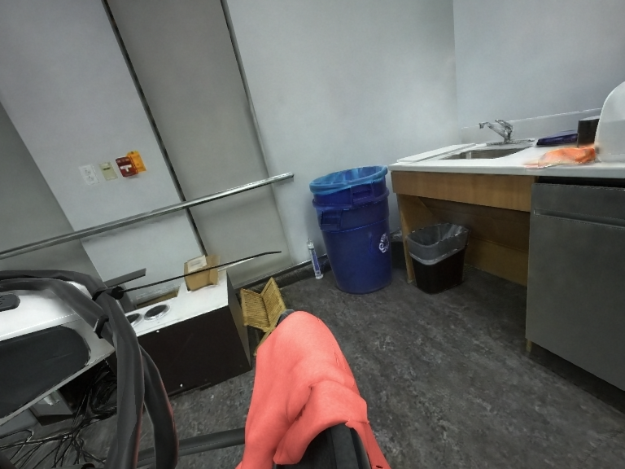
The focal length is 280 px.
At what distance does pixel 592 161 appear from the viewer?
2.884 ft

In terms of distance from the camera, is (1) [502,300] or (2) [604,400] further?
(1) [502,300]

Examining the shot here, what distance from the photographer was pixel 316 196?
1.930 meters

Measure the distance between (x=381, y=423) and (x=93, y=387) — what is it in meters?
1.566

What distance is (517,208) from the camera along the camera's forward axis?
1.099m

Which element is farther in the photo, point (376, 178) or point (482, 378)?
point (376, 178)

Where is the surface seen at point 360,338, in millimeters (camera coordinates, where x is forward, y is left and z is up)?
(1609, -278, -607)

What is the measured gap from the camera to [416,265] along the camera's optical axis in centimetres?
186.6

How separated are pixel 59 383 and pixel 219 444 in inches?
20.37

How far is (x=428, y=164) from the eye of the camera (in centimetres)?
149.0

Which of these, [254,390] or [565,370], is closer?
[254,390]

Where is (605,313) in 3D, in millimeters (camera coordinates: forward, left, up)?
(914, -972, -261)

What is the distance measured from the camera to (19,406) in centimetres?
9.1

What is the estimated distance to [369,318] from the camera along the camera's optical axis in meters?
1.751

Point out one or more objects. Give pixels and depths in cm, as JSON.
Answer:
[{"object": "red cloth", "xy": [286, 382], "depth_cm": 24.9}, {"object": "blue bins", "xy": [356, 243], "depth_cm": 185.0}, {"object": "waste bin", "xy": [440, 261], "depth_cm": 176.1}, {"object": "flat white slab", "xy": [425, 155], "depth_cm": 174.4}]

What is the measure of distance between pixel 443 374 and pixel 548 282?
59.5 centimetres

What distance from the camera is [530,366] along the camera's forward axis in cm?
121.7

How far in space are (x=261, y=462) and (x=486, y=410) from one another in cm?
122.2
